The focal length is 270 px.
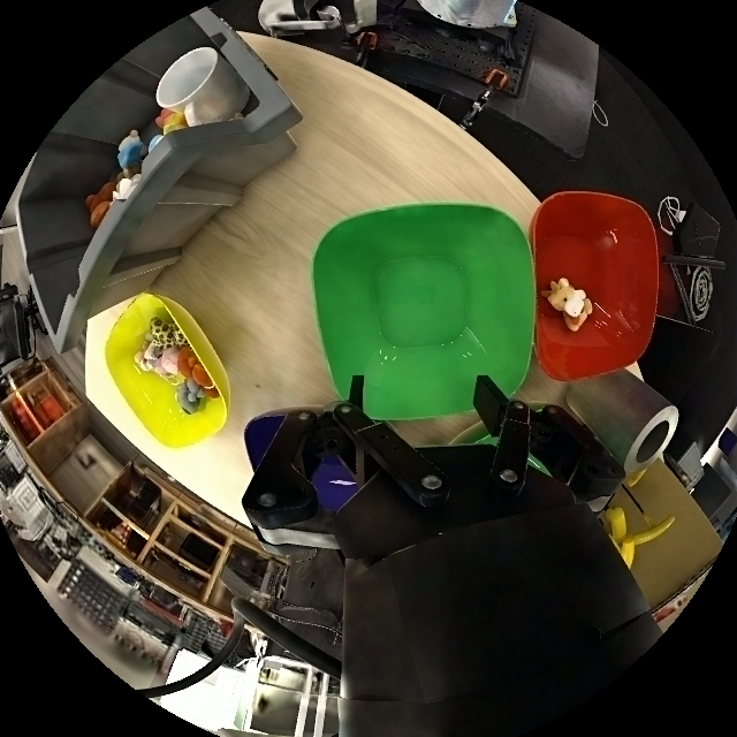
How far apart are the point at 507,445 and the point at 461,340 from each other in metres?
0.238

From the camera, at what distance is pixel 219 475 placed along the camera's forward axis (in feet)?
1.502

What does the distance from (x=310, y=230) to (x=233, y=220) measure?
4.02 inches

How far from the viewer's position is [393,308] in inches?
11.90

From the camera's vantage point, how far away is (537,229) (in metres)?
0.233

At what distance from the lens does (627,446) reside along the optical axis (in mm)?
198

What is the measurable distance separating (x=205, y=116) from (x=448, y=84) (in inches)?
14.13

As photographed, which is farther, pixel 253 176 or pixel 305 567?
pixel 305 567

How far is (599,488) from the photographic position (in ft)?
0.228

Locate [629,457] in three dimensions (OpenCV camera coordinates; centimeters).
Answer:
(29.4, 10.1, 19.6)

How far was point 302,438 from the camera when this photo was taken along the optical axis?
0.102 m

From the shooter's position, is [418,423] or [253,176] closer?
[253,176]

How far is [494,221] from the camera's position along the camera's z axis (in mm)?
201

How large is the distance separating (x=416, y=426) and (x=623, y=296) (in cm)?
34.4

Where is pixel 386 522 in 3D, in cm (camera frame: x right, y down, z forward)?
(0.5, 4.3, 6.8)

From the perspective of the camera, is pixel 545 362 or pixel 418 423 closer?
pixel 545 362

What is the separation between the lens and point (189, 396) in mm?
327

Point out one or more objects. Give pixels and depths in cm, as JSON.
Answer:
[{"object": "red bowl", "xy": [598, 255], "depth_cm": 24.4}, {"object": "green bowl", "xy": [375, 280], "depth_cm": 29.0}, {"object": "pink plush toy", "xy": [168, 359], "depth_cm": 30.6}]
